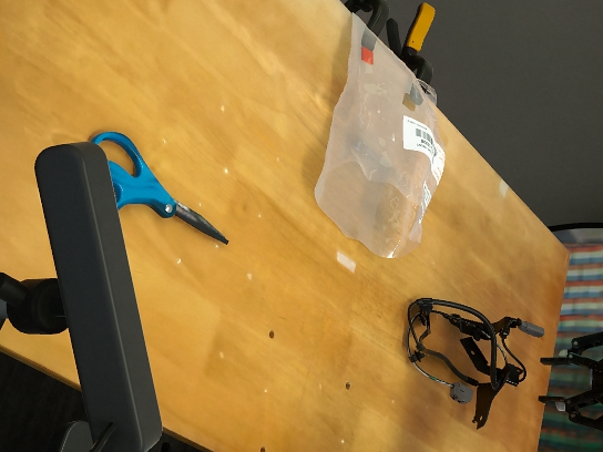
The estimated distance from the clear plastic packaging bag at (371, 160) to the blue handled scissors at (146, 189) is 32 cm.
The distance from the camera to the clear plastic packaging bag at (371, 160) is 119 cm.
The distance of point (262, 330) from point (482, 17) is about 80 cm.
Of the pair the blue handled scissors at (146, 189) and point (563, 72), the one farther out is point (563, 72).
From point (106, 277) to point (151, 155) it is 51 cm.
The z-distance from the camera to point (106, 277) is 51 cm.
